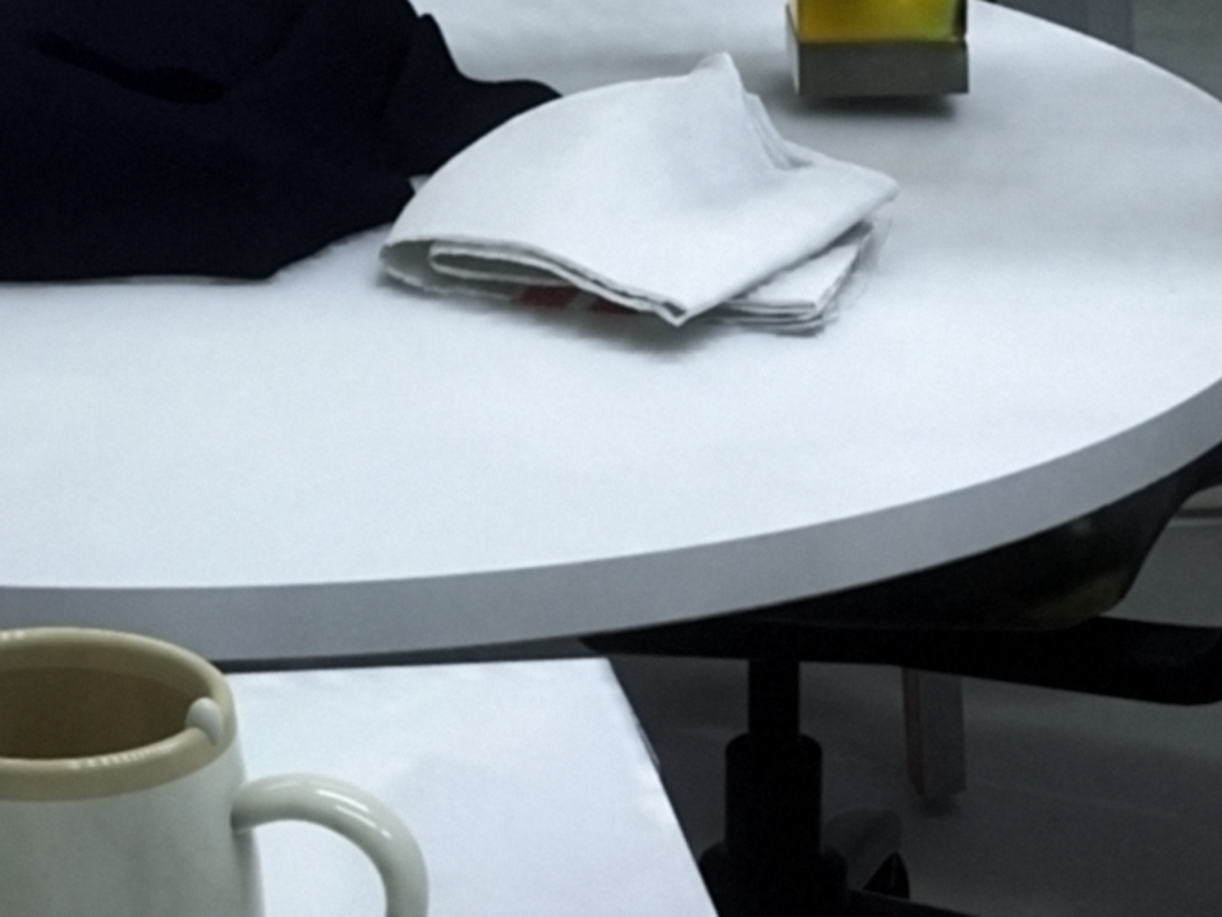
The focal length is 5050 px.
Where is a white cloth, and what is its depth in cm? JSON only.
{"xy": [761, 227], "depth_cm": 185.3}
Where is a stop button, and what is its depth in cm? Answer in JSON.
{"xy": [897, 35], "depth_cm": 208.5}
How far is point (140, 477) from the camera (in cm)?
165.3
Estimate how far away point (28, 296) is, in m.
1.84
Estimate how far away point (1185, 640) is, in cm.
250.8
